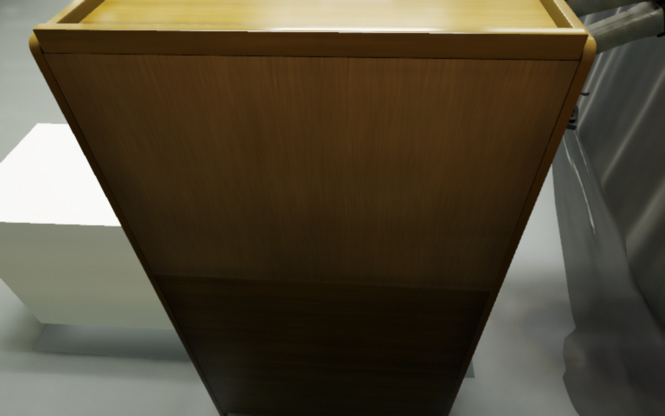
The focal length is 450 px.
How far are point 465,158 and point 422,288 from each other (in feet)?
0.876

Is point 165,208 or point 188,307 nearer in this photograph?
point 165,208

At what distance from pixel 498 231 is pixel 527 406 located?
2.735 feet

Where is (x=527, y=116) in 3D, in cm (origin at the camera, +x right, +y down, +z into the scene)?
(21.3, -10.0, 48.9)

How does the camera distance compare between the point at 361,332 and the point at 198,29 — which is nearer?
the point at 198,29

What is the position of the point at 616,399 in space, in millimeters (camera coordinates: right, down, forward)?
(768, 518, 1211)

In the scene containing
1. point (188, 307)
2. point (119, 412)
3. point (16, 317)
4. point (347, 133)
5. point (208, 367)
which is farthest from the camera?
point (16, 317)

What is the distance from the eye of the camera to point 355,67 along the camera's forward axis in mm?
463

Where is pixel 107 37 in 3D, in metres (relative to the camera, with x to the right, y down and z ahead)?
(-0.231, -0.175, 0.461)

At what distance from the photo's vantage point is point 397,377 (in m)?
0.953

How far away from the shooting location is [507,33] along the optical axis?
0.427 meters

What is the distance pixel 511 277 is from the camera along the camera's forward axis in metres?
1.513

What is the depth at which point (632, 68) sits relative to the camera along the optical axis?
163.3cm

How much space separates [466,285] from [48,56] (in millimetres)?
633

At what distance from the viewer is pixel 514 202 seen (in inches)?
22.75

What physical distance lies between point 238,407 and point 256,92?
921 millimetres

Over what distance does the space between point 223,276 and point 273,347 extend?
23.7 centimetres

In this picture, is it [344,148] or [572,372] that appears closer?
[344,148]

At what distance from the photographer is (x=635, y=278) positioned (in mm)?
1433

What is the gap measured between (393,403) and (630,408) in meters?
0.669

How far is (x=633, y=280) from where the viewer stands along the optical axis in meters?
1.480

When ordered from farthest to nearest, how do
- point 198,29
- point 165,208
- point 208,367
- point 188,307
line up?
point 208,367 → point 188,307 → point 165,208 → point 198,29

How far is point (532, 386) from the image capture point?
125.1 centimetres
